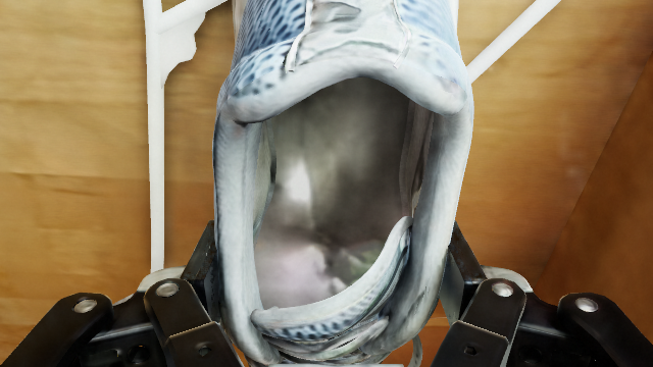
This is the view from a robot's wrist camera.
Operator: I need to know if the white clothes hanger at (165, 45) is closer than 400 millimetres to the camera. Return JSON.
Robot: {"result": true}
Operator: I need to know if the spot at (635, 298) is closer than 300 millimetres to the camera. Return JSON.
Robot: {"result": true}
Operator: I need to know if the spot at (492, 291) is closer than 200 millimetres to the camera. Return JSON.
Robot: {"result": true}
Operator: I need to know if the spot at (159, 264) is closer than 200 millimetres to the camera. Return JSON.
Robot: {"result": false}
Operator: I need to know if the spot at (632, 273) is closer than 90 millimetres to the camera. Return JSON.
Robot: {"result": false}
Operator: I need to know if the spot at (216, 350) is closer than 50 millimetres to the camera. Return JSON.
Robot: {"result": false}
